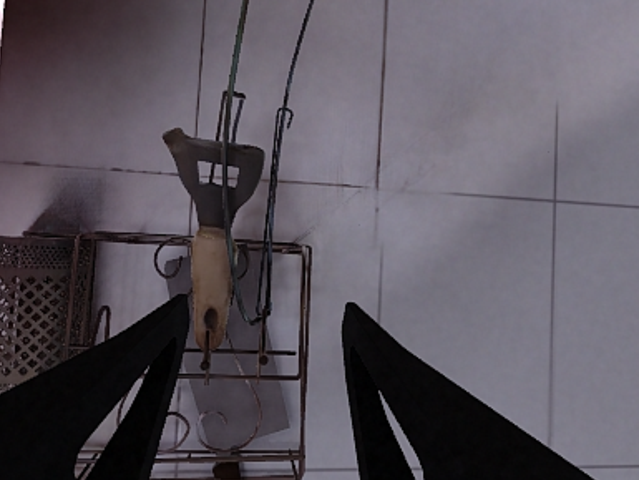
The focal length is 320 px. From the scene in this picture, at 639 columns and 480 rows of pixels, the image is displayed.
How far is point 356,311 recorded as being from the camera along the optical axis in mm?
106

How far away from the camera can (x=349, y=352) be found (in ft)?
0.356

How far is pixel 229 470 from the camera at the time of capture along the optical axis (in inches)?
12.05

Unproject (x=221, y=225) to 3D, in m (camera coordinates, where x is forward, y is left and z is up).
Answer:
(0.194, 0.067, 0.011)

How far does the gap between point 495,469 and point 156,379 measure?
0.281 feet

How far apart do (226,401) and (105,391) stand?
0.288 m

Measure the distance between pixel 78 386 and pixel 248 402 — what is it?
0.297 m

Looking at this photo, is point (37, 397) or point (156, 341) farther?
point (156, 341)

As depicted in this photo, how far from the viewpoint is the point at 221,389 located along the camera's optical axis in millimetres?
310

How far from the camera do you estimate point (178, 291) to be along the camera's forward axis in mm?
295

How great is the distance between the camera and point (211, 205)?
19.0 centimetres

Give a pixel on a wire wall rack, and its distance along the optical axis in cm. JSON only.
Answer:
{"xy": [264, 361], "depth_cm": 20.4}

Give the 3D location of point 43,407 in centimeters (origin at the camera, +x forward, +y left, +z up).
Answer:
(4.8, 4.7, -2.7)

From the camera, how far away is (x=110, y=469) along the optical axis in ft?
0.254

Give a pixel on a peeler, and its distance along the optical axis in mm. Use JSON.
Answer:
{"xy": [193, 151], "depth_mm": 183}

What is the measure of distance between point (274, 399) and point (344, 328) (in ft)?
0.820

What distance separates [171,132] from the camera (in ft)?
0.584

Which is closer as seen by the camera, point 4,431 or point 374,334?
point 4,431
